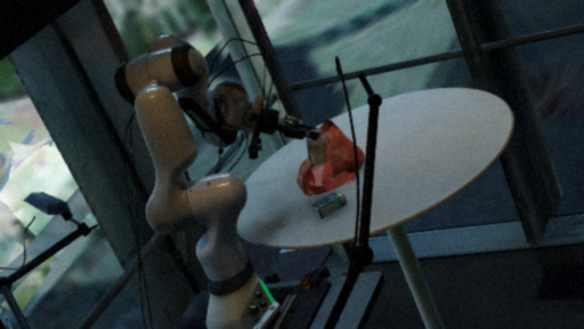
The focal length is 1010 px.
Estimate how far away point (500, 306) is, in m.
3.977
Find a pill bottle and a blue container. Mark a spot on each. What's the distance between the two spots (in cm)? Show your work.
Pill bottle: pixel (315, 151), depth ~ 291.0 cm
Blue container: pixel (330, 200), depth ~ 285.2 cm
Offset in the image plane ~ 14.6 cm
Depth offset = 291.0 - 285.2 = 5.8 cm
Distance = sqrt(offset in the image plane**2 + depth offset**2) = sqrt(14.6**2 + 5.8**2) = 15.7 cm
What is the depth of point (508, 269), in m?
4.180
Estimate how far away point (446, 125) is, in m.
3.087
